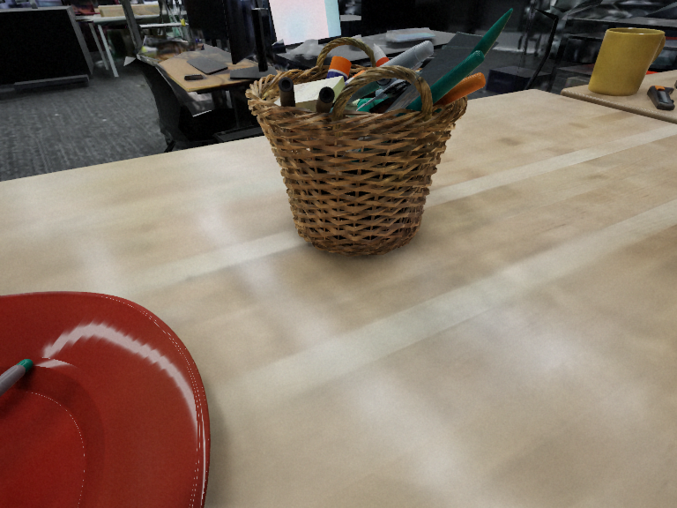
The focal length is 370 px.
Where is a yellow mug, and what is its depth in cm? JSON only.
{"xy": [622, 64], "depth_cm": 64.8}
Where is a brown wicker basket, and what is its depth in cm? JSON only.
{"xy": [403, 159], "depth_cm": 24.1}
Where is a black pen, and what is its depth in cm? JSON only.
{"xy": [290, 101], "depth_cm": 21.4}
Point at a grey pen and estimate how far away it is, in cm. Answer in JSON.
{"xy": [18, 369], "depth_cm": 17.6}
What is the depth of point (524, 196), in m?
0.38
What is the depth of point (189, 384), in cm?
17.8
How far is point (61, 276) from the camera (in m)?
0.29
